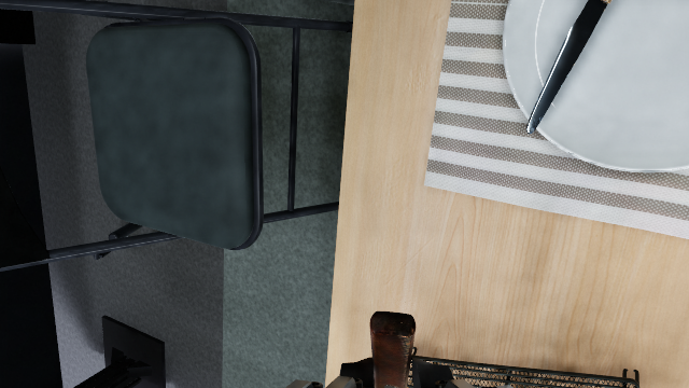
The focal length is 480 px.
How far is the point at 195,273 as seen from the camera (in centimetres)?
151.3

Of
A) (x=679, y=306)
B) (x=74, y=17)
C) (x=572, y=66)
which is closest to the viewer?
(x=572, y=66)

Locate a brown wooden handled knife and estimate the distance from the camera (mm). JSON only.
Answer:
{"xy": [580, 28], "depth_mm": 348}

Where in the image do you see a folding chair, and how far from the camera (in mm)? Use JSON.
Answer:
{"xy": [186, 77], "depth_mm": 767}

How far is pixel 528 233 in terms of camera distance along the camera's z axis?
422mm

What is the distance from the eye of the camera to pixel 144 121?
0.83 meters

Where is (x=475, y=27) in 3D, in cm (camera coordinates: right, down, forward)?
(10.9, -13.8, 40.1)

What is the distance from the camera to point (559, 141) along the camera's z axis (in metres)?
0.38

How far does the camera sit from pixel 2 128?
4.342 feet

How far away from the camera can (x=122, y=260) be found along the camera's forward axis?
1.66 meters

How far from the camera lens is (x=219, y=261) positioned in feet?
4.77

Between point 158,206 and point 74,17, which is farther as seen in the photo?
point 74,17

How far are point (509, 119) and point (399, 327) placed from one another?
0.27 metres

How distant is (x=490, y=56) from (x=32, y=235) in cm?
77.5

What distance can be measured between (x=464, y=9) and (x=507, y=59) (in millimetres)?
60

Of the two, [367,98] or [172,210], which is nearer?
[367,98]

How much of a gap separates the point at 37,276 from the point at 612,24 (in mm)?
1671

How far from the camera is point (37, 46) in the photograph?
1602mm

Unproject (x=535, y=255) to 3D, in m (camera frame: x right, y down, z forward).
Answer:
(0.168, 0.054, 0.424)

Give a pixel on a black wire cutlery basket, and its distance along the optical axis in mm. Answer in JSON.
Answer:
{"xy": [549, 373], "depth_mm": 410}
